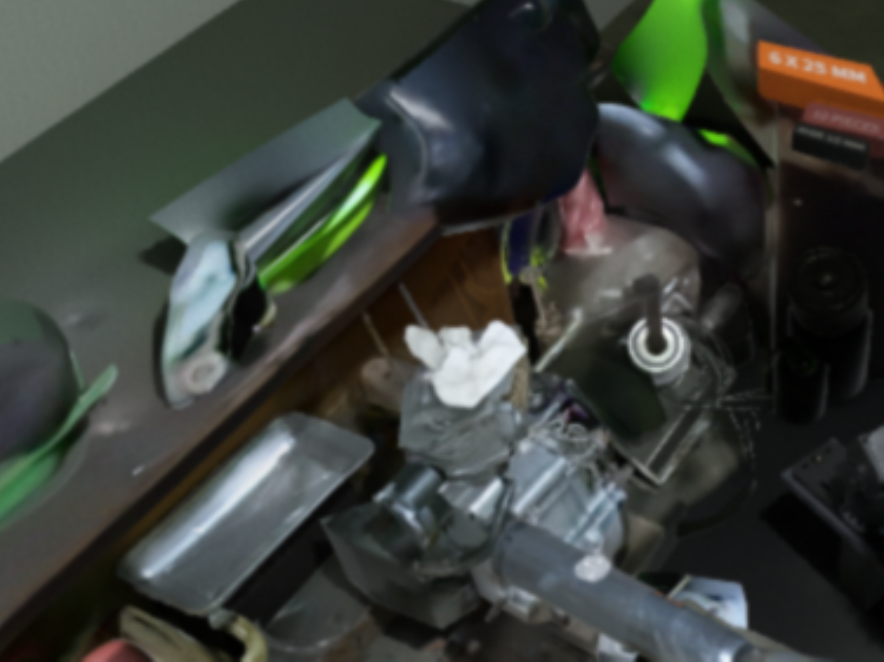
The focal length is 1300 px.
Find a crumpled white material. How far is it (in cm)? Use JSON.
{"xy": [463, 387], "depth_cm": 133.3}
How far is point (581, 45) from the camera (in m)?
1.505
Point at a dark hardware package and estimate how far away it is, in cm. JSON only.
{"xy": [856, 154], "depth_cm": 152.0}
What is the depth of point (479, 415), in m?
1.309
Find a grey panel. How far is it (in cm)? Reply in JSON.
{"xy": [305, 156], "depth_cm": 126.2}
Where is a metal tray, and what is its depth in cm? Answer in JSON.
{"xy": [185, 559], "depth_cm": 151.3}
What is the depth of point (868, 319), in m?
1.712
